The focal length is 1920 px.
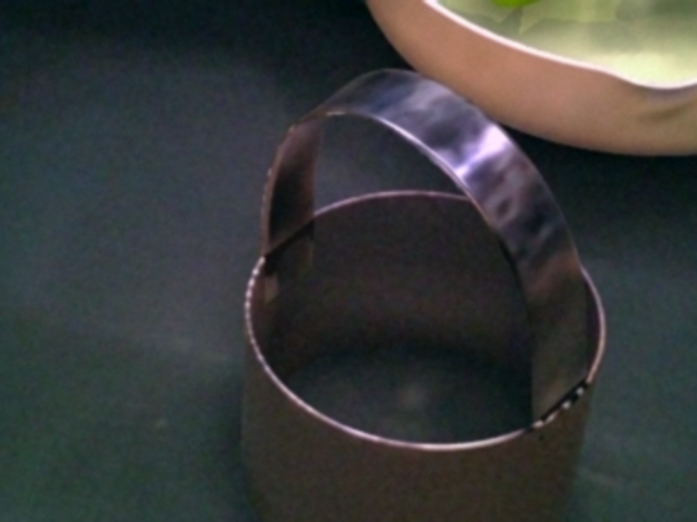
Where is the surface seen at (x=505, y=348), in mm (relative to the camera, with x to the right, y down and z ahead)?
(27, 15, 325)

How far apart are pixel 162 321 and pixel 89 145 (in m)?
0.05

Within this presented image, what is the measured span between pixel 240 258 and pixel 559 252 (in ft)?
0.32

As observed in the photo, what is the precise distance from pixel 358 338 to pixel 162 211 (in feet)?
0.16

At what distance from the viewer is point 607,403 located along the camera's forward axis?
32.6cm

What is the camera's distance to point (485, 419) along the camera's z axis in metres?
0.32

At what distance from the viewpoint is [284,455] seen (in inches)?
11.21

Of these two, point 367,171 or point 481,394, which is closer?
point 481,394

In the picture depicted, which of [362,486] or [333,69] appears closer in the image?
[362,486]

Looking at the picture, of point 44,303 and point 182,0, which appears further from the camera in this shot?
point 182,0

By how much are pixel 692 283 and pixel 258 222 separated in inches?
3.15

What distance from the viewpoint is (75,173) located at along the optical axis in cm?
36.1

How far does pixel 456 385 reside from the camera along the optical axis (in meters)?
0.33

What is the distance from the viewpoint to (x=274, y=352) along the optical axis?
0.32 meters

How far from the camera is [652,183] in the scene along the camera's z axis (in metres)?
0.37

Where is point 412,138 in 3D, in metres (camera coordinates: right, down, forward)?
(0.009, -0.016, 0.259)

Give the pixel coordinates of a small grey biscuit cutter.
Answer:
[461,258]

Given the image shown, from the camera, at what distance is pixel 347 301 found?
32.2 cm
